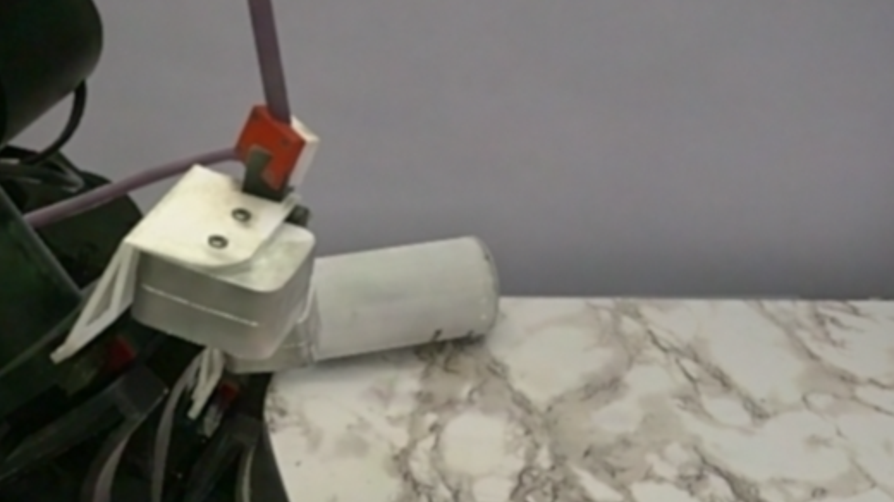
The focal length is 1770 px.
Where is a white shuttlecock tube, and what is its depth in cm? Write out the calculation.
Position in the image: (427, 284)
Opposite edges: (396, 247), (410, 345)
Size in pixels = sqrt((410 - 396)**2 + (345 - 247)**2) = 99 px
True size ~ 6.5 cm
Distance = focal length * true size / size in pixels = 1770 * 6.5 / 99 = 116.2 cm
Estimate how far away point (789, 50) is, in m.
1.218
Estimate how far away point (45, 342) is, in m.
0.511
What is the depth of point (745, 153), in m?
1.254
